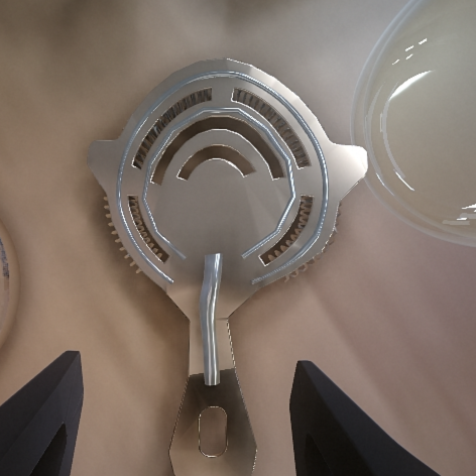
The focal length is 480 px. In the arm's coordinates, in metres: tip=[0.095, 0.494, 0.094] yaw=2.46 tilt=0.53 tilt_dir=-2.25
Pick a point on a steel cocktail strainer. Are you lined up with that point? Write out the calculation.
Steel cocktail strainer: at (216, 279)
Where the gripper would land: (188, 333)
Offset right in the picture ~ 0.008 m
Offset up in the picture ~ 0.019 m
Picture right, in the arm's axes = (cos(yaw), sin(yaw)) = (cos(2.46), sin(2.46)) = (-0.777, 0.630)
Picture up, in the arm's axes = (-sin(yaw), cos(yaw)) = (-0.630, -0.777)
Move = offset right * picture right + offset up * picture up = 0.008 * (-0.777, 0.630) + 0.019 * (-0.630, -0.777) = (-0.018, -0.010) m
New position = tip + move = (0.095, 0.494) + (-0.018, -0.010) = (0.077, 0.484) m
Length of the move = sqrt((-0.018)**2 + (-0.010)**2) = 0.021 m
Lined up (within 0.02 m)? 0.021 >= 0.02, so no
